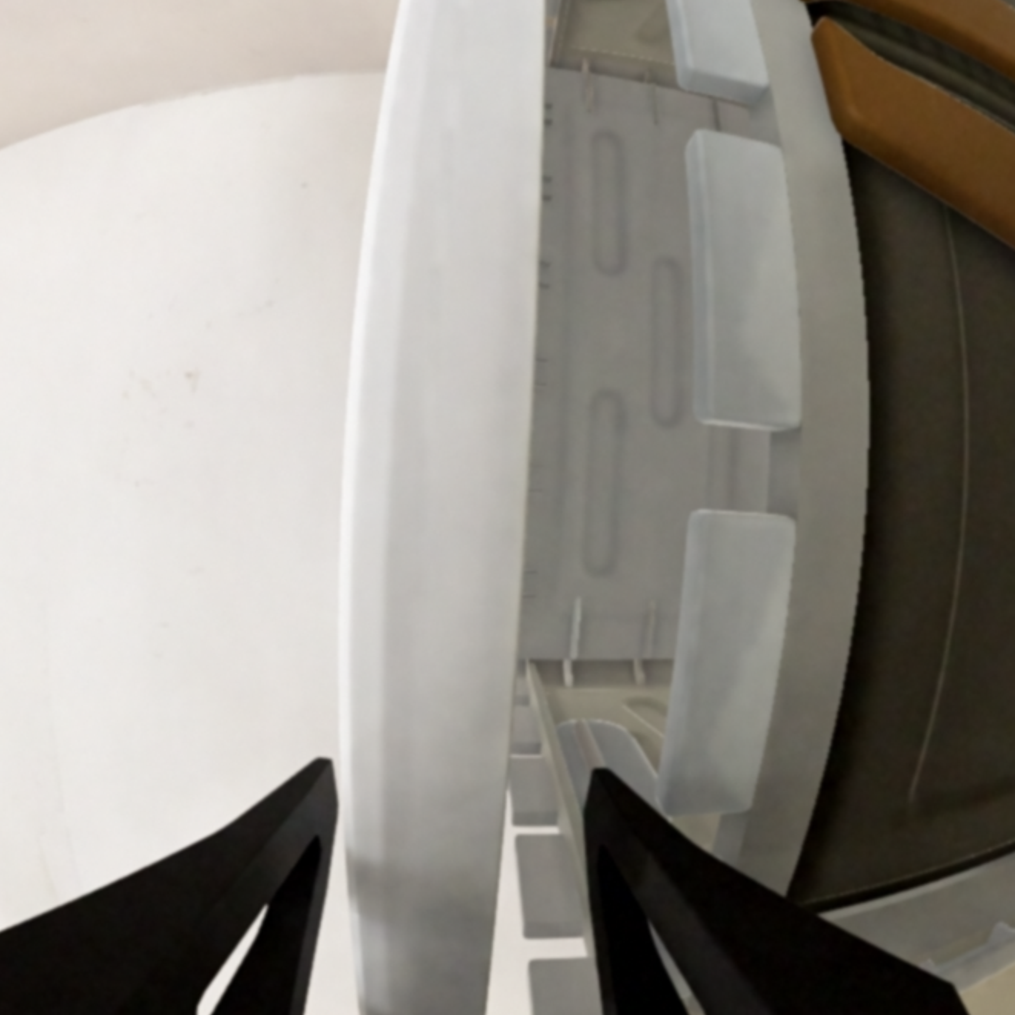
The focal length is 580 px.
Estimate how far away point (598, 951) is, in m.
0.080
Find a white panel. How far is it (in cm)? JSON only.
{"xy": [462, 312], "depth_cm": 5.9}
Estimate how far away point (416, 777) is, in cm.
6.3
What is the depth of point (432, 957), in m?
0.066
